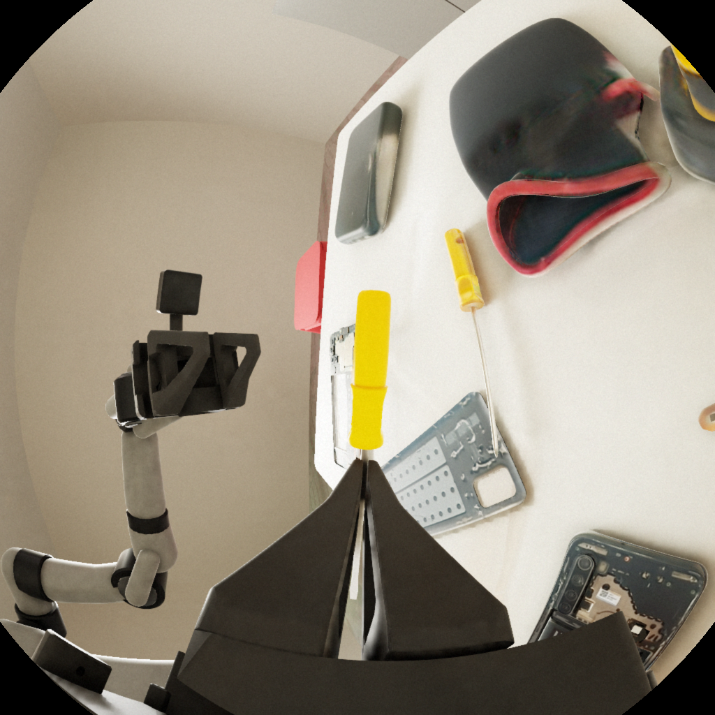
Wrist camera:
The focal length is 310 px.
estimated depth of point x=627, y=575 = 2.7 inches
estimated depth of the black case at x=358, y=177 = 10.6 inches
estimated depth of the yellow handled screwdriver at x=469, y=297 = 6.3 inches
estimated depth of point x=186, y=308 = 10.3 inches
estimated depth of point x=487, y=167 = 4.9 inches
